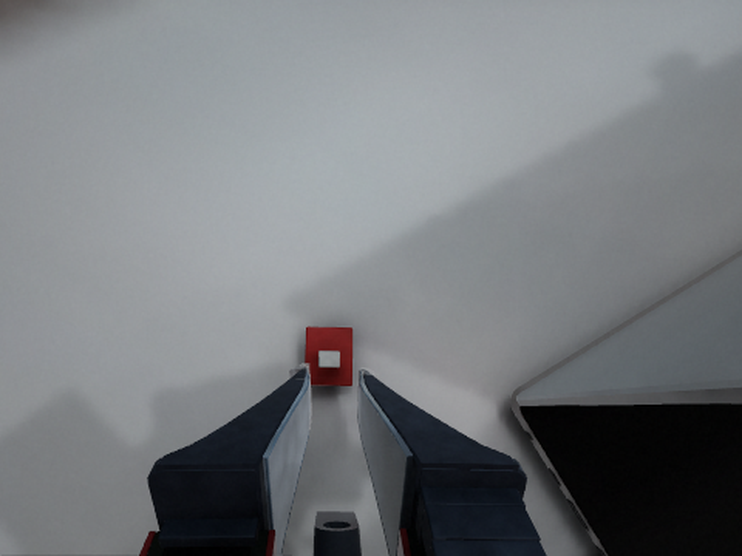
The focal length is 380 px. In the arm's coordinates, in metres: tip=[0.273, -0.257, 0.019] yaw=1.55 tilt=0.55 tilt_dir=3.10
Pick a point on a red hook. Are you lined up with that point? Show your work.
Red hook: pixel (322, 345)
Spot straight below the gripper: (332, 374)
Offset right in the picture: about -0.005 m
Offset up in the picture: about 0.014 m
Picture right, in the arm's axes = (cos(yaw), sin(yaw)) = (cos(1.55), sin(1.55)) = (0.021, 1.000)
Picture up, in the arm's axes = (-sin(yaw), cos(yaw)) = (-1.000, 0.021)
Move = offset right * picture right + offset up * picture up = -0.005 * (0.021, 1.000) + 0.014 * (-1.000, 0.021) = (-0.014, -0.005) m
Target = tip + move = (0.273, -0.257) + (-0.014, -0.005) = (0.259, -0.262) m
Length of the move = sqrt((-0.014)^2 + (-0.005)^2) = 0.015 m
Lined up (within 0.02 m)? 0.015 < 0.02, so yes
